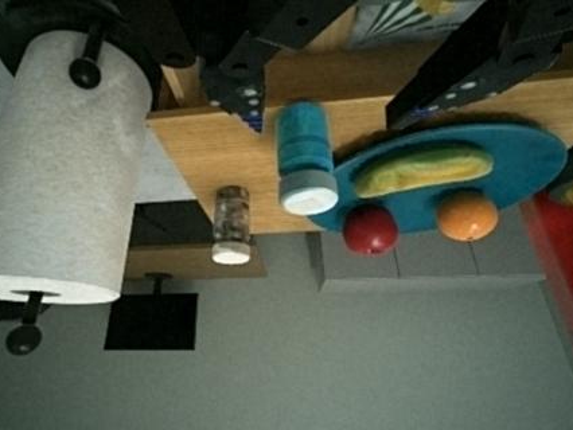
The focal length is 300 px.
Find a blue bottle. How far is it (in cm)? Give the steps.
Position in the image: (303, 128)
Endpoints: (276, 142), (329, 136)
Apparent span = √((329 − 276)² + (142 − 136)²) = 53 px
Actual span ≈ 4.2 cm
Distance = focal length × actual span ÷ apparent span = 300 × 4.2 ÷ 53 = 23.8 cm
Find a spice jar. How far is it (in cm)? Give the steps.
Position in the image: (229, 226)
Endpoints: (232, 185), (232, 241)
Apparent span = 241 − 185 = 56 px
Actual span ≈ 6.9 cm
Distance = focal length × actual span ÷ apparent span = 300 × 6.9 ÷ 56 = 37.0 cm
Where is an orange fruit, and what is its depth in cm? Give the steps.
Position in the image: (459, 223)
Endpoints: (466, 190), (466, 240)
Apparent span = 240 − 190 = 50 px
Actual span ≈ 5.9 cm
Distance = focal length × actual span ÷ apparent span = 300 × 5.9 ÷ 50 = 35.4 cm
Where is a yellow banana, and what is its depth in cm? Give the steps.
Position in the image: (408, 163)
Endpoints: (418, 146), (425, 185)
Apparent span = √((425 − 418)² + (185 − 146)²) = 40 px
Actual span ≈ 3.6 cm
Distance = focal length × actual span ÷ apparent span = 300 × 3.6 ÷ 40 = 27.0 cm
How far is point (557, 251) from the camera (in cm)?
32.9
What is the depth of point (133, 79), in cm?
35.8
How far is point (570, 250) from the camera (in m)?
0.322
